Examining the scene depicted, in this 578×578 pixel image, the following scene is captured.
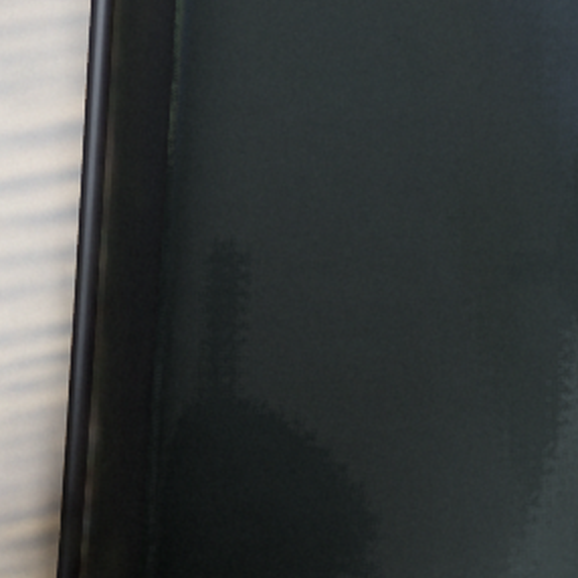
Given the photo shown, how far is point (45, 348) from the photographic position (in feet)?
0.457

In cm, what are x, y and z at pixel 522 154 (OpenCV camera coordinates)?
(2.3, -1.3, 13.9)

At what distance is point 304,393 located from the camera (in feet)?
0.443

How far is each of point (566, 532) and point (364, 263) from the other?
0.113ft

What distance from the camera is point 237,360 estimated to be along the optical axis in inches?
5.28

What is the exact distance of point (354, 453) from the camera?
13.6cm

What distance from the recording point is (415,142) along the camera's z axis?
0.451 feet

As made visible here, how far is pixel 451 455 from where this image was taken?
0.137 metres

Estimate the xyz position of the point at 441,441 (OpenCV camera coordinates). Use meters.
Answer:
(0.015, 0.016, 0.137)

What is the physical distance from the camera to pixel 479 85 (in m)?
0.138

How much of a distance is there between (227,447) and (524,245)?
0.036 meters

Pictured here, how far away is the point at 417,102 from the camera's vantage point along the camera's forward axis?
0.451 ft

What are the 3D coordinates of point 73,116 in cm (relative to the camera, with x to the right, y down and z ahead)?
(-2.2, -1.8, 14.1)

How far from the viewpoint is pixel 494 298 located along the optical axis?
138 millimetres
